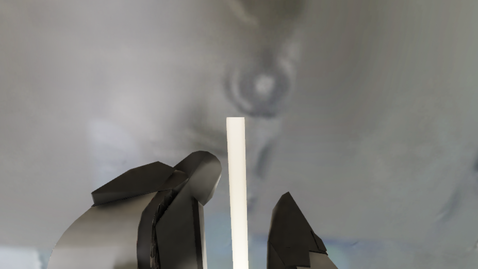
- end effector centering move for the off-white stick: left by 0.1 inches / down by 0.8 inches
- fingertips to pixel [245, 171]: 0.5 inches
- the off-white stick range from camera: 5.5 inches
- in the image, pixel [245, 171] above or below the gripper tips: above
